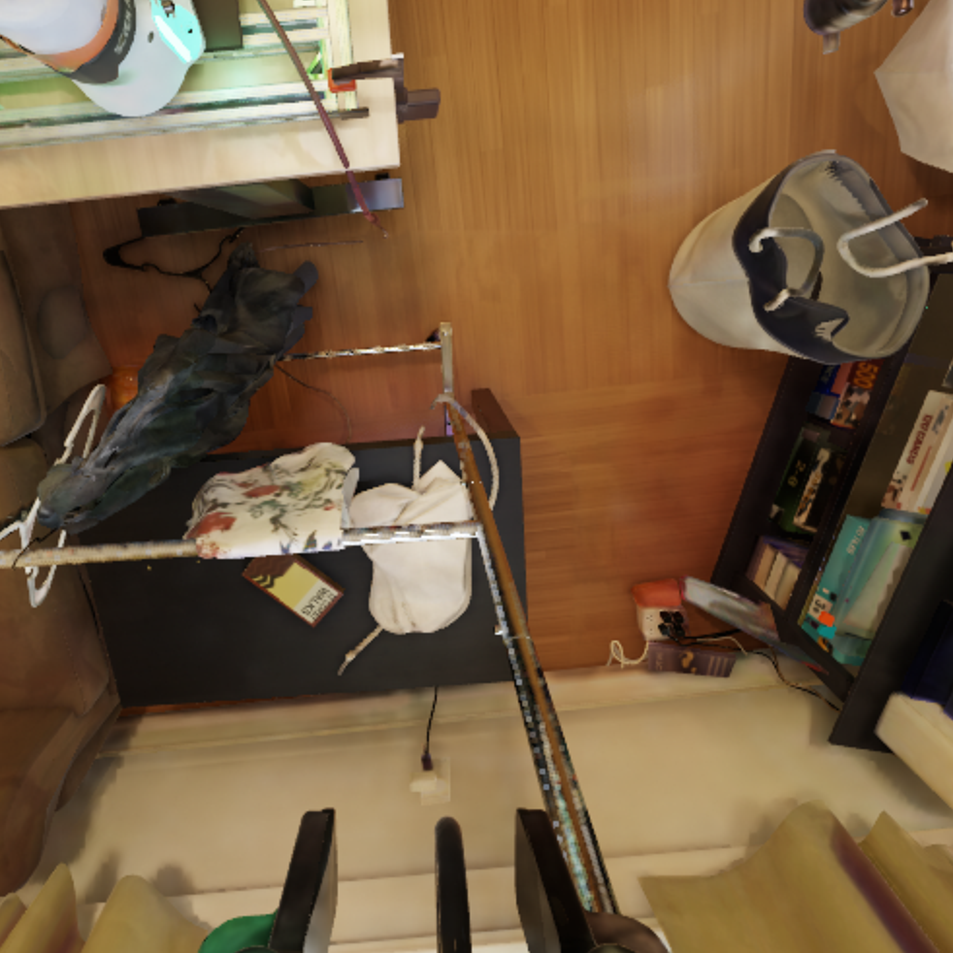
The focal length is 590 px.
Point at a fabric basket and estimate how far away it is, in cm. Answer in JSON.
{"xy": [864, 268], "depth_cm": 119.2}
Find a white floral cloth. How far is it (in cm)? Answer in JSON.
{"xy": [315, 499], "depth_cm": 81.6}
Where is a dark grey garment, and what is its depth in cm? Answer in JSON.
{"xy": [220, 360], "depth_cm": 99.5}
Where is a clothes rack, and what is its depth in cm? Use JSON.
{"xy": [563, 785], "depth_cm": 36.7}
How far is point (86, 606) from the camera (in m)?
1.350
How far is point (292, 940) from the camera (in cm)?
9.7
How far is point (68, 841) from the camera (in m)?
1.457
